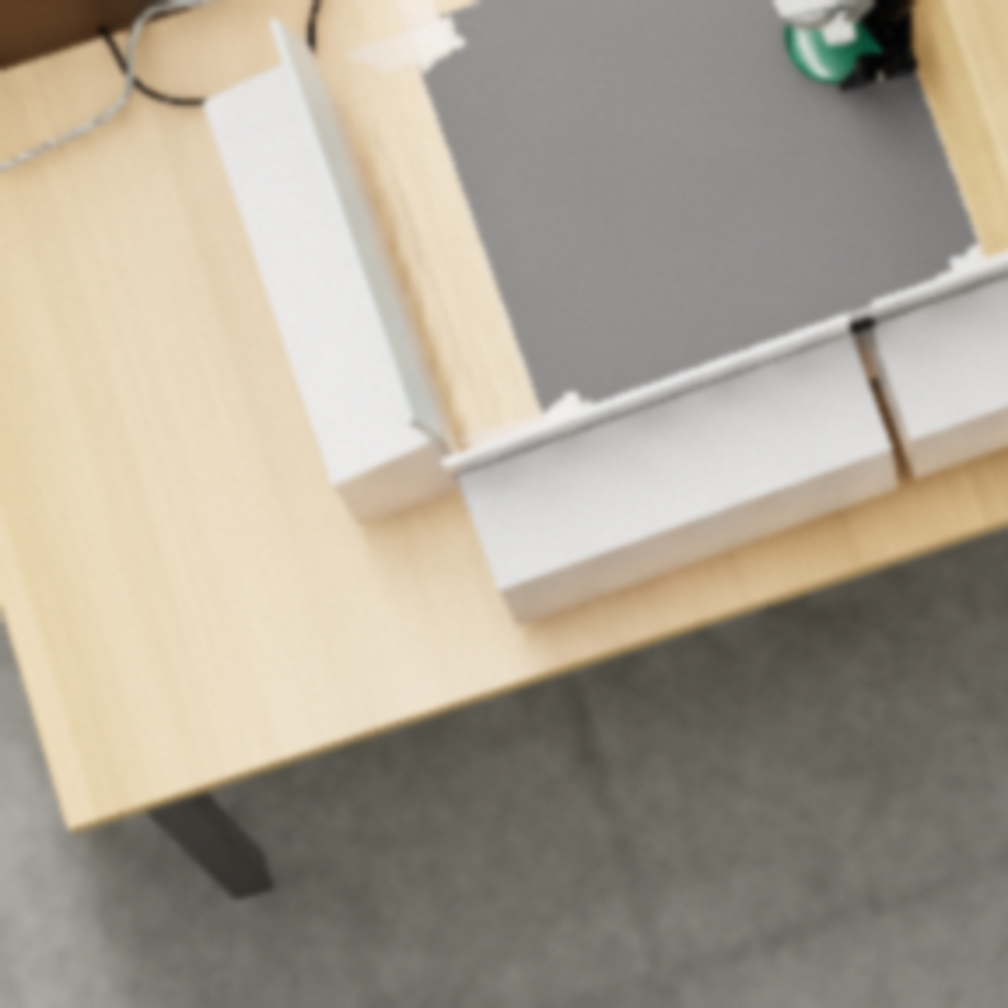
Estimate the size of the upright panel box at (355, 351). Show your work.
True size ≈ 37.9 cm
Opposite edges: (261, 73), (408, 507)
Size in the image = √((408 − 261)² + (507 − 73)²) = 458 px
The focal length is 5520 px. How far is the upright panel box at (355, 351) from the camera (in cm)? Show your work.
Distance = focal length × true size ÷ size in the image = 5520 × 37.9 ÷ 458 = 456.8 cm
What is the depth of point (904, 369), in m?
4.483
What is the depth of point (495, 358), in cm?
467.2
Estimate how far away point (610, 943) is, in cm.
530.2
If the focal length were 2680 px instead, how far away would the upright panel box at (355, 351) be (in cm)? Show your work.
Distance = focal length × true size ÷ size in the image = 2680 × 37.9 ÷ 458 = 221.8 cm
